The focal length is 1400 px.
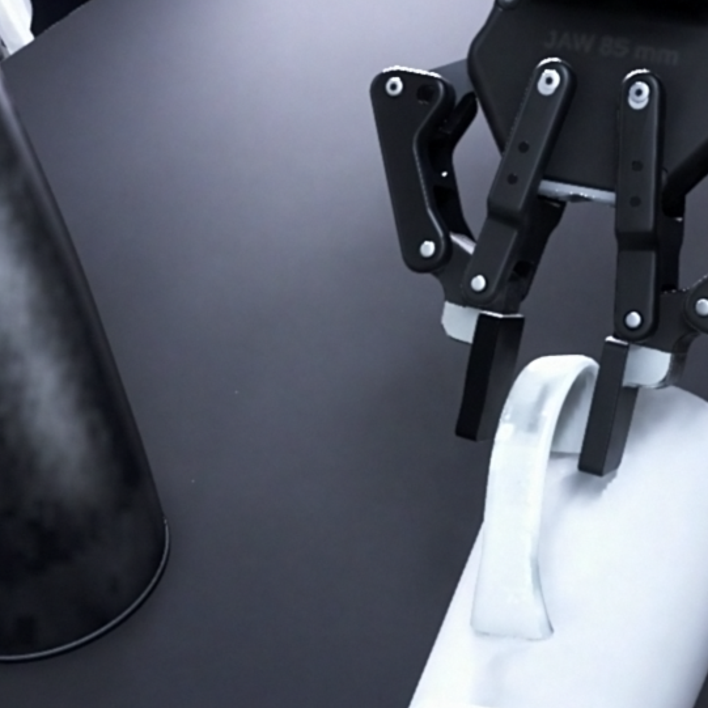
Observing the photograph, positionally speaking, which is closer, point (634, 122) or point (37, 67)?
point (634, 122)

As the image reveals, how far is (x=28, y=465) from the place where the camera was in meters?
0.435

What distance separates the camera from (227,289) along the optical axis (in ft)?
2.122

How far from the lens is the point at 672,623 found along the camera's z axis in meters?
0.380

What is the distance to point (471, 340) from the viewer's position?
0.400 metres

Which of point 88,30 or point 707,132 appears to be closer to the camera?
point 707,132

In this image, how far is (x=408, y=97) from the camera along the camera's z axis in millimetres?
401

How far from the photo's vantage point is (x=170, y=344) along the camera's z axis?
2.029ft

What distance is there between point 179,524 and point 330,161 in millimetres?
264

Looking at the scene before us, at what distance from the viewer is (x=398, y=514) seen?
515 millimetres

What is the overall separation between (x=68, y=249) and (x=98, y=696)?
0.151 m

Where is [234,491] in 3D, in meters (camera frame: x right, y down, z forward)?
(-0.046, 0.053, 0.537)

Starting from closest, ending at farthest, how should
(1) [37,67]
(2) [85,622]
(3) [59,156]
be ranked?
(2) [85,622] → (3) [59,156] → (1) [37,67]

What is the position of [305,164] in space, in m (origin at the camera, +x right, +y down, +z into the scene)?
(-0.025, -0.098, 0.728)

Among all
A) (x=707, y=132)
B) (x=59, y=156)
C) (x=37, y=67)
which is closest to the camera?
(x=707, y=132)

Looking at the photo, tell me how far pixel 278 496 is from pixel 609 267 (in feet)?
0.629

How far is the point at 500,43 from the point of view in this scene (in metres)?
0.392

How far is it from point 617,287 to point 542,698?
11.0 centimetres

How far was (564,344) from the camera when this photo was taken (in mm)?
582

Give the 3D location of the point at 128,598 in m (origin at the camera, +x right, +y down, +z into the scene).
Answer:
(-0.079, 0.086, 0.489)

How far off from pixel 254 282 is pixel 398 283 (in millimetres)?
68
